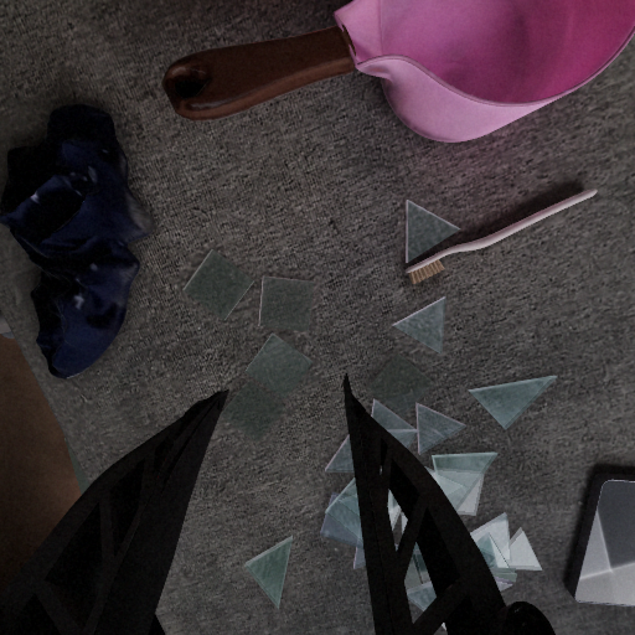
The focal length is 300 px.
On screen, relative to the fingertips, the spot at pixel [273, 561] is lower.
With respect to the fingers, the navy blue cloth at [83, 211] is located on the left.
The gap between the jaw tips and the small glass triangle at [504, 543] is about 37.7 cm.
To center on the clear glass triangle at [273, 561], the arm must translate left.
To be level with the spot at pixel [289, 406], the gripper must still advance 11.5 cm.
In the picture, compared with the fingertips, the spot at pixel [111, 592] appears lower.
